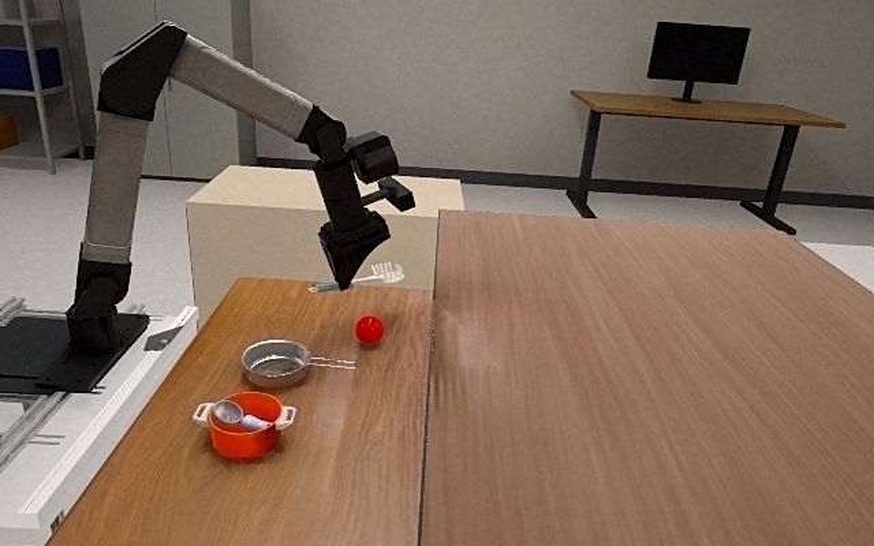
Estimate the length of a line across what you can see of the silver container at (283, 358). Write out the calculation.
Real size ≈ 16.5 cm
Edges: (243, 363), (357, 363)
Apparent size = 357 - 243 = 114 px
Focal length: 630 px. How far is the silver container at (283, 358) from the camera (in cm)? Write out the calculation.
Distance = focal length * real size / apparent size = 630 * 16.5 / 114 = 91.2 cm
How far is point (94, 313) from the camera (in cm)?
83.7
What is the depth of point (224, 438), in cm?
72.7
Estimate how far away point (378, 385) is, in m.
0.901
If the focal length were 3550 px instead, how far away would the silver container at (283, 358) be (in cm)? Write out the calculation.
Distance = focal length * real size / apparent size = 3550 * 16.5 / 114 = 513.8 cm
